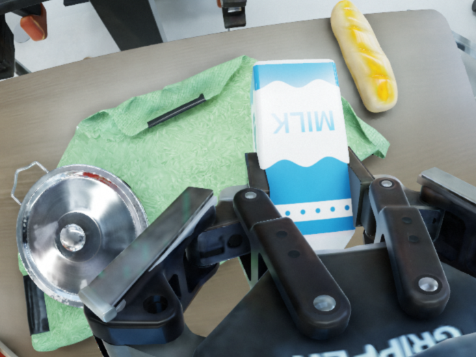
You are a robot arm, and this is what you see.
1. Figure out whether the toy bread loaf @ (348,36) lies left or right of the hand.
right
2. How far should the end effector advance along its axis to be level with the toy bread loaf, in cm?
13.2 centimeters
3. As the gripper's camera sees it, which way, up or down, to aim at the toy bread loaf?
up
